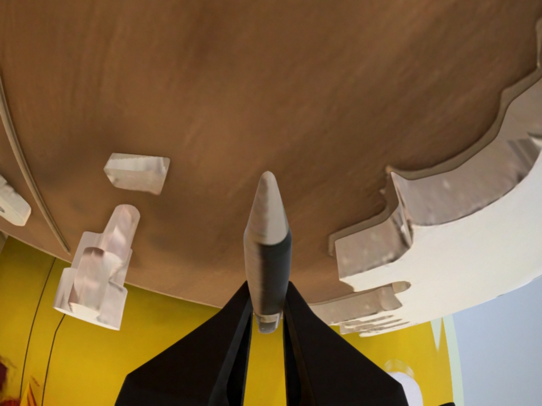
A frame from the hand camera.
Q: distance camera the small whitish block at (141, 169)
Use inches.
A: 2.8 in
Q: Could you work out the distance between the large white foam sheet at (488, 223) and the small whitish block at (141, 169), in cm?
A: 11.9 cm
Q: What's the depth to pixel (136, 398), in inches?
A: 1.4 in
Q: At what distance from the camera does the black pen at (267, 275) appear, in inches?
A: 2.7 in
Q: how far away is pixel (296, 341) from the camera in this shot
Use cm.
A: 6.5 cm
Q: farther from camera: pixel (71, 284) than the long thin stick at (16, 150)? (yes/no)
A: Yes
